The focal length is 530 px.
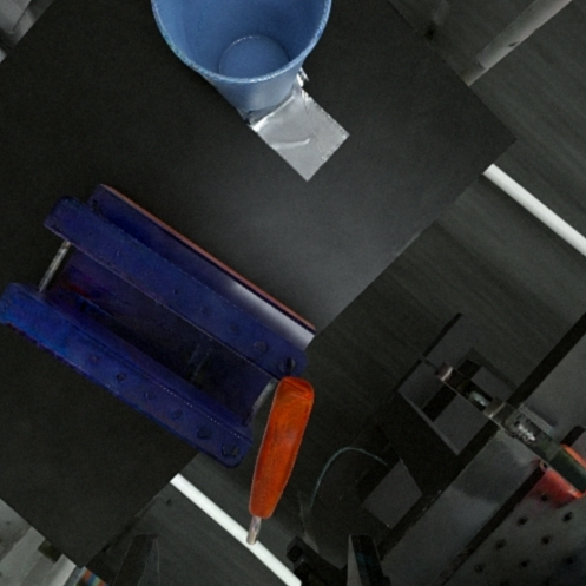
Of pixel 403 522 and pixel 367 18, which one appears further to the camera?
pixel 403 522

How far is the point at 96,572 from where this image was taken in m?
1.398

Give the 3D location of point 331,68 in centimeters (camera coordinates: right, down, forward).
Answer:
(2.9, -16.7, 40.3)

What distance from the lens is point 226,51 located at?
1.293ft

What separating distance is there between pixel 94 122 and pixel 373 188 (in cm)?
21.8

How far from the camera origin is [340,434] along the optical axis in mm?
1429

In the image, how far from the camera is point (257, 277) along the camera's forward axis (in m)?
0.415

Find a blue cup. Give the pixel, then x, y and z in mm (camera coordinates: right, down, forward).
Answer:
(263,43), at (-22, -183, 395)

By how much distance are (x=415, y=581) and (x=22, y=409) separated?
354mm

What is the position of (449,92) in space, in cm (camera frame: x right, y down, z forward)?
(11.7, -15.0, 40.7)

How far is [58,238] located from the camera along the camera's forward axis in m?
0.408

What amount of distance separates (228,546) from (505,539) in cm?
120.8

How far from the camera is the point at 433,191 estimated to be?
0.414 metres

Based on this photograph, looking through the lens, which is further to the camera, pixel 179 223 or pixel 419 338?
pixel 419 338

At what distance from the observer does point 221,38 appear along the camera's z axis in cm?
37.7

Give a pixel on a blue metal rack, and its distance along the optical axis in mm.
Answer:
[138, 320], 413 mm

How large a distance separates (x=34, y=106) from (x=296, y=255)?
229mm

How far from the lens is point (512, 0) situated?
1344mm

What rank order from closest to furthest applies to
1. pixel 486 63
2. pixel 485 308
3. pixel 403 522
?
pixel 403 522, pixel 486 63, pixel 485 308
